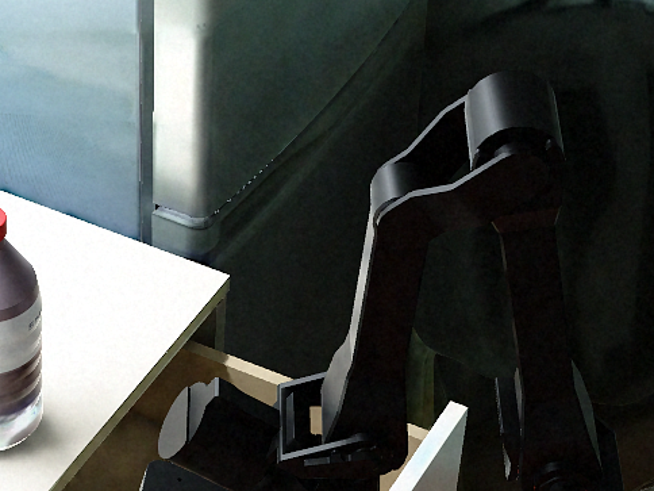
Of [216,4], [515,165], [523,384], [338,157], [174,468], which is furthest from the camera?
[338,157]

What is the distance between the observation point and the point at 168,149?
1.974m

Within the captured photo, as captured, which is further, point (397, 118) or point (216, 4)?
point (397, 118)

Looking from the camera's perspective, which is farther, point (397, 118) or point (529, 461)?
point (397, 118)

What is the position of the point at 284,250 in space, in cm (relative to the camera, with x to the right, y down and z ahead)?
(-3.7, 0.5, 216.0)

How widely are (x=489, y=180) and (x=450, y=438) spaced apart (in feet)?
1.397

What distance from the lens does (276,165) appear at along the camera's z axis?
2.081 meters

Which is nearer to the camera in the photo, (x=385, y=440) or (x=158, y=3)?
(x=385, y=440)

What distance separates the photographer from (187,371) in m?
1.959

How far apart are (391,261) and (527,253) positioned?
0.281 feet

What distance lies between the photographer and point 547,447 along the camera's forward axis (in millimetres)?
1630

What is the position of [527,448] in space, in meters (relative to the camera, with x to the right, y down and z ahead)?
(0.132, 0.134, 1.631)

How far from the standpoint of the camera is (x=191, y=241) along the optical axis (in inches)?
79.32

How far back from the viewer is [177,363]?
195.9 centimetres

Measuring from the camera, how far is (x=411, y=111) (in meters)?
2.399

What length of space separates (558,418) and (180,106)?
470 mm

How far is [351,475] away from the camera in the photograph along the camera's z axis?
1.637 meters

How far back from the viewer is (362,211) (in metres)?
2.325

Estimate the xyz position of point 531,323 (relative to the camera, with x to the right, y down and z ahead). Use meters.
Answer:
(0.131, 0.050, 1.582)

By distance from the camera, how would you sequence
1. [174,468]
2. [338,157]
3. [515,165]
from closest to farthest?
[515,165] → [174,468] → [338,157]

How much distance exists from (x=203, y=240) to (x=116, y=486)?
214 mm

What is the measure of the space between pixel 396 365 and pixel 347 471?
81 mm

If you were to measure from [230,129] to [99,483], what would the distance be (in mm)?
299
